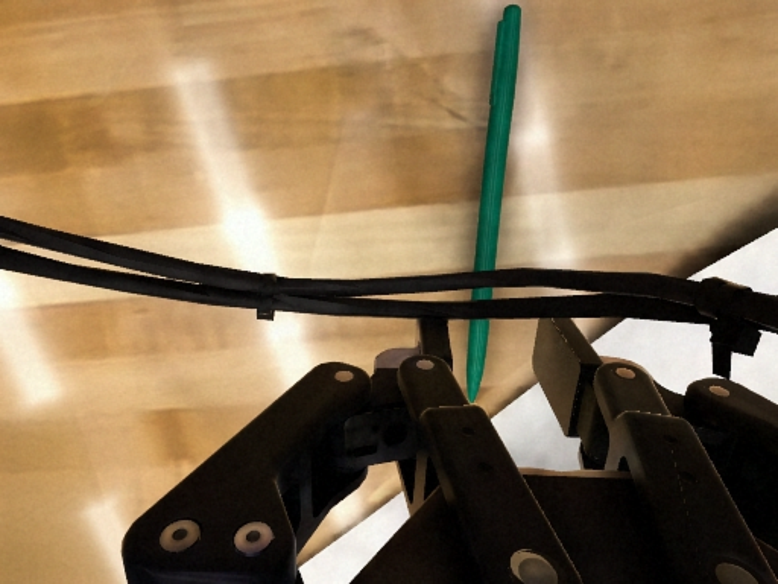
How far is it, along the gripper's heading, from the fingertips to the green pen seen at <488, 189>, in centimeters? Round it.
About 4 centimeters.
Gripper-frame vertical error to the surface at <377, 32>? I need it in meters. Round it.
Up: 0.09 meters.
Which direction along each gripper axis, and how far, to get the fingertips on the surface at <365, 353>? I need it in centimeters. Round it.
Left: 4 centimeters, down: 3 centimeters and forward: 4 centimeters.
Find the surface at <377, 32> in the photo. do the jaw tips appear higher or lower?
Lower.
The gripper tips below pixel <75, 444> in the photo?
No.
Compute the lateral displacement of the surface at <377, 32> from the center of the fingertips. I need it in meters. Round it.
Left: 0.04 meters.
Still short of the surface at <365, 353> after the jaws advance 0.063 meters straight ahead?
No.
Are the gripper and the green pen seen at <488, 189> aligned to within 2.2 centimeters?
No.
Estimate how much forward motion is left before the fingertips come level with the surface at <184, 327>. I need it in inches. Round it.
About 2 inches.
